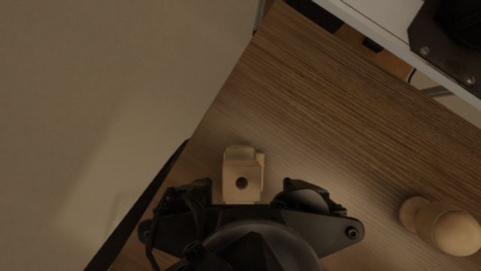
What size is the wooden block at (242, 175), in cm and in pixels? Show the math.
True size ≈ 3.5 cm
Edges: (242, 160), (242, 201)
Size in the image = 201 - 160 = 41 px
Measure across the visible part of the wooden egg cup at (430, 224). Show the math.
True size ≈ 4.4 cm
Edges: (422, 240), (442, 202)
Size in the image = sqrt((442 - 422)^2 + (240 - 202)^2) = 43 px
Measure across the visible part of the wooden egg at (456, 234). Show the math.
True size ≈ 4.0 cm
Edges: (456, 210), (456, 255)
Size in the image = 255 - 210 = 45 px
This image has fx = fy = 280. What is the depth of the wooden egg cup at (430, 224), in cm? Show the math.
Depth = focal length * true size / size in the image = 280 * 4.4 / 43 = 28.7 cm
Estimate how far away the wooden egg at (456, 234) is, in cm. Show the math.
Depth = focal length * true size / size in the image = 280 * 4.0 / 45 = 24.9 cm
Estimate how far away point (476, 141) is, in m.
0.320
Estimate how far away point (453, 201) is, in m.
0.321
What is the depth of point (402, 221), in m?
0.316
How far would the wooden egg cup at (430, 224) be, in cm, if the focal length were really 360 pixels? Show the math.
Depth = focal length * true size / size in the image = 360 * 4.4 / 43 = 36.8 cm
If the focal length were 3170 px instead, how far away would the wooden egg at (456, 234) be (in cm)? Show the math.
Depth = focal length * true size / size in the image = 3170 * 4.0 / 45 = 281.8 cm
